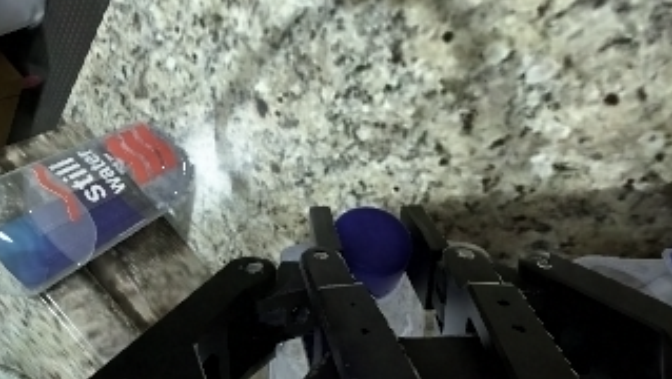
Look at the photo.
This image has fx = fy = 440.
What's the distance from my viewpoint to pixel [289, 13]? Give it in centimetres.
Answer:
About 24 centimetres.
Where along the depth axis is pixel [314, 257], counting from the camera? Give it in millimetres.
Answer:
About 121 millimetres.
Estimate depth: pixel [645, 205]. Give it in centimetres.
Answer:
About 21 centimetres.
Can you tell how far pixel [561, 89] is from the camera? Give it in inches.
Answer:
About 8 inches.
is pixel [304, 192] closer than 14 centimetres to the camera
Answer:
No.
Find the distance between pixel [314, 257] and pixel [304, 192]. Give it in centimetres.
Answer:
About 17 centimetres.
